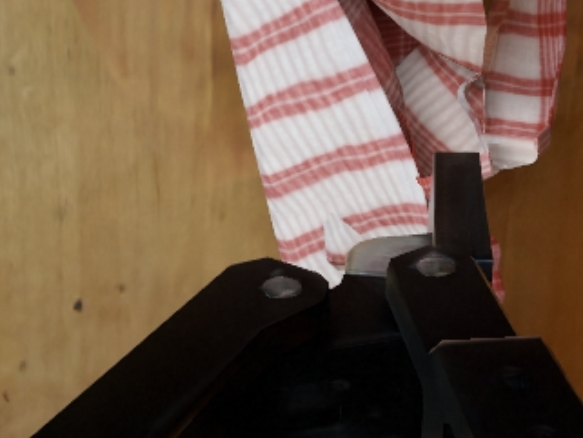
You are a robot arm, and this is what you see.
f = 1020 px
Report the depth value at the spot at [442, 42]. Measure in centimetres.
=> Around 38.1 centimetres
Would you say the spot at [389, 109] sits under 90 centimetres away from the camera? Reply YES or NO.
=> YES
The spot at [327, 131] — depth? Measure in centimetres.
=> Around 39.7 centimetres
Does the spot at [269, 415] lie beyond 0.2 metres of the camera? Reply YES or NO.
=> NO
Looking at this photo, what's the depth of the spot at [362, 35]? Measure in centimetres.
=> Around 40.7 centimetres
